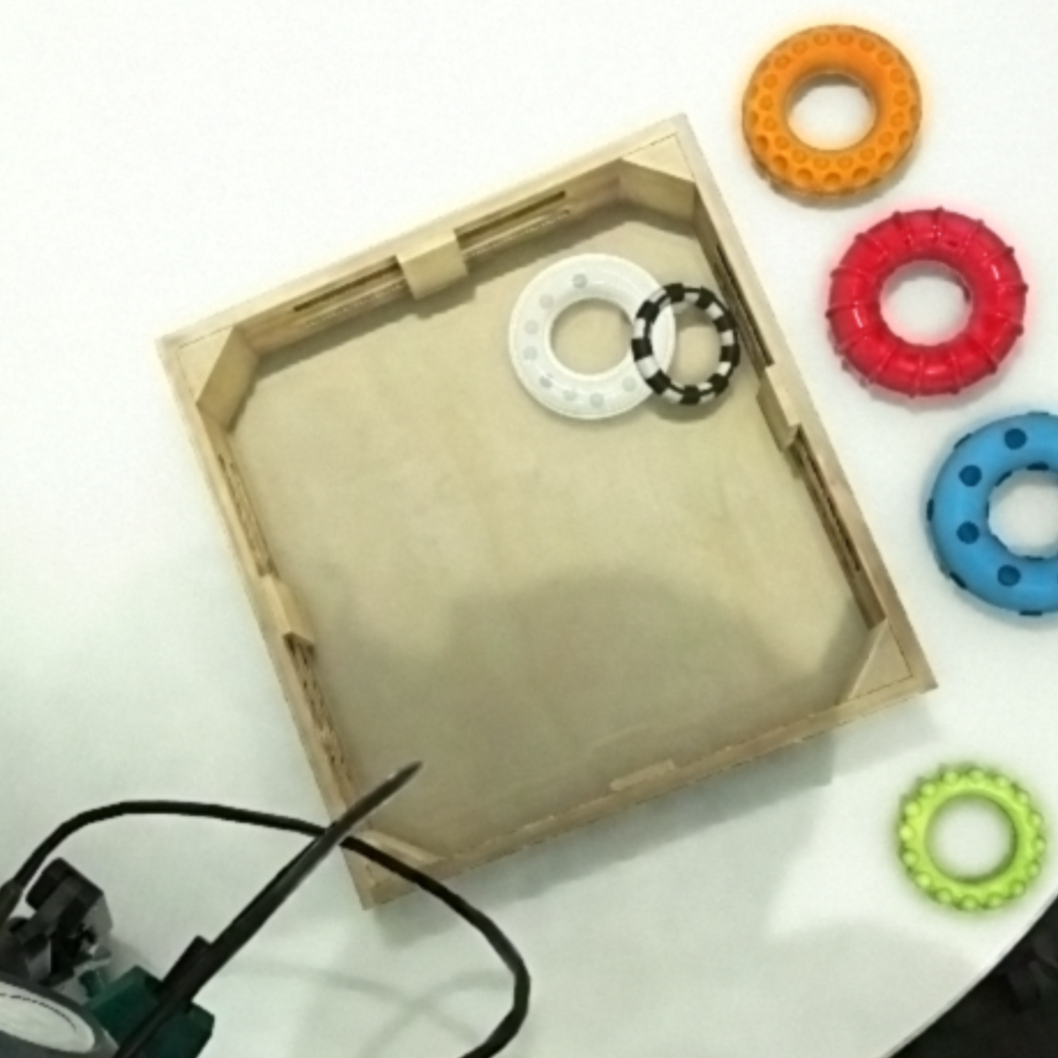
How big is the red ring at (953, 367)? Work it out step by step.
True span: about 9.3 cm
Edges: (829, 291), (1025, 313)
Span in the image = sqrt((1025 - 829)^2 + (313 - 291)^2) = 197 px
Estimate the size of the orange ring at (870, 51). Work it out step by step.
True span: about 8.8 cm
Edges: (742, 110), (922, 110)
Span in the image = 922 - 742 = 180 px
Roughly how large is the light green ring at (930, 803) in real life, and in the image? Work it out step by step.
True span: about 6.3 cm
Edges: (903, 819), (1037, 859)
Span in the image = sqrt((1037 - 903)^2 + (859 - 819)^2) = 140 px
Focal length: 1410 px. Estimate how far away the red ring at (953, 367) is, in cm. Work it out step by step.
Depth = focal length * true span / span in the image = 1410 * 9.3 / 197 = 66.6 cm
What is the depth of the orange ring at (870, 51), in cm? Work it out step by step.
Depth = focal length * true span / span in the image = 1410 * 8.8 / 180 = 68.9 cm
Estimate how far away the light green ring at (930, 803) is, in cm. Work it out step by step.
Depth = focal length * true span / span in the image = 1410 * 6.3 / 140 = 63.5 cm
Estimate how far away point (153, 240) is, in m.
0.767
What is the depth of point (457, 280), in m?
0.736
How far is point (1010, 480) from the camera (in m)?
0.695
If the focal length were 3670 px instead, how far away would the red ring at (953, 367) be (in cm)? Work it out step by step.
Depth = focal length * true span / span in the image = 3670 * 9.3 / 197 = 173.3 cm
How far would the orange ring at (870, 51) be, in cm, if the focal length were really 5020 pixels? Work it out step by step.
Depth = focal length * true span / span in the image = 5020 * 8.8 / 180 = 245.4 cm
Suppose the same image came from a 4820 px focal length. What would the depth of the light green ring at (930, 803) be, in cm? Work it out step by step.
Depth = focal length * true span / span in the image = 4820 * 6.3 / 140 = 216.9 cm
